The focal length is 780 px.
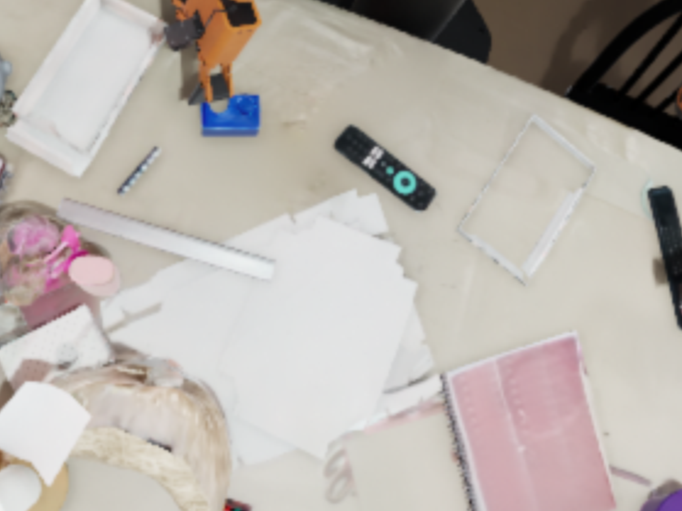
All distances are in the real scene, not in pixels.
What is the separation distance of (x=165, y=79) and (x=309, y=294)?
0.364 meters

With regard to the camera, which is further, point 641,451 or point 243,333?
point 641,451

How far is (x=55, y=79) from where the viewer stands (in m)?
1.032

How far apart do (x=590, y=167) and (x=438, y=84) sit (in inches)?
10.71

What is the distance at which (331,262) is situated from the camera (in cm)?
107.1

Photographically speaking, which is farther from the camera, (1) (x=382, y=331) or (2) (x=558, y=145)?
(2) (x=558, y=145)

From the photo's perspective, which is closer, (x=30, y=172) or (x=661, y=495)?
(x=30, y=172)

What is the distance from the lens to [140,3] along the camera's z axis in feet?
3.519

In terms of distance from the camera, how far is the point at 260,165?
3.531 feet

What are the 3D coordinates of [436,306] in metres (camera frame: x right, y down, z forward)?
(0.135, 0.073, 1.099)

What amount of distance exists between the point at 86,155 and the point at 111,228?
10.6cm

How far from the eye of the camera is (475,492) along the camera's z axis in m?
1.066

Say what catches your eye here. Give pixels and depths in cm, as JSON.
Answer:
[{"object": "blue tape dispenser", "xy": [221, 125], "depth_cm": 103.4}, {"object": "paper towel roll", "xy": [37, 416], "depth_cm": 82.4}, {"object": "pink spiral notebook", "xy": [556, 448], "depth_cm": 109.8}, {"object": "white sheet", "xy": [245, 433], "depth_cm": 102.1}]

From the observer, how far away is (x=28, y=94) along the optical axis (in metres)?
0.990

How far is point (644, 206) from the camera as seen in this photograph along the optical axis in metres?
1.191

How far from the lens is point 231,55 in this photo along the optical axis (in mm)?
809

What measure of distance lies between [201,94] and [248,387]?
15.42 inches

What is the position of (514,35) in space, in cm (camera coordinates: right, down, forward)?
(48.0, -59.7, 205.2)
